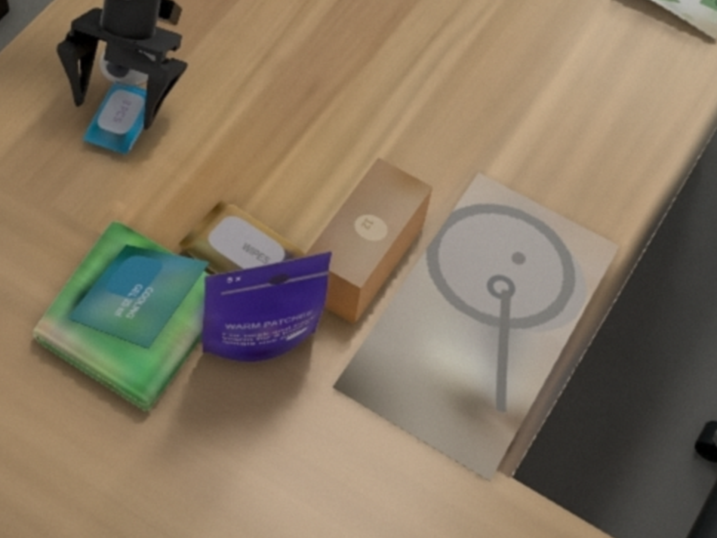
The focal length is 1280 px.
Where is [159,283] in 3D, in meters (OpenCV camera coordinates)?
(-0.199, 0.015, 1.283)

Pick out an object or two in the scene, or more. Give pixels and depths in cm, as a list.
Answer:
- teal sachet (125, 307): 126.6 cm
- brown cardboard box (375, 223): 128.9 cm
- flat grey sheet (479, 387): 128.5 cm
- purple package (257, 313): 120.4 cm

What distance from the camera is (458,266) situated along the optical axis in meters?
1.358

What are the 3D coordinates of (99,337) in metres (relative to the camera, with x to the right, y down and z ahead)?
(-0.252, 0.067, 1.252)

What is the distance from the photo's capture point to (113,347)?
4.093ft

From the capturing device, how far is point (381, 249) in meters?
1.274

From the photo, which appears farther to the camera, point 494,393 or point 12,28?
point 12,28

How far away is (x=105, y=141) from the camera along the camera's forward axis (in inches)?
54.65

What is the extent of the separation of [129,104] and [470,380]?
1.579 feet

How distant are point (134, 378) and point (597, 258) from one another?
1.663 feet

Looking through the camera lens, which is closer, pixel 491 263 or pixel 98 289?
pixel 98 289

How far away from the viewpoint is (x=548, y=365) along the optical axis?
130.7cm

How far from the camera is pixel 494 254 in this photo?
1369 mm

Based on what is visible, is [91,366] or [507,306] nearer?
[91,366]

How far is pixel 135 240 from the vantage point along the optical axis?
4.300ft

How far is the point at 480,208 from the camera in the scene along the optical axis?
1.397 metres

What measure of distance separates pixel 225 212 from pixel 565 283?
364 millimetres

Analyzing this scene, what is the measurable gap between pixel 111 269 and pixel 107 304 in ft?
0.137
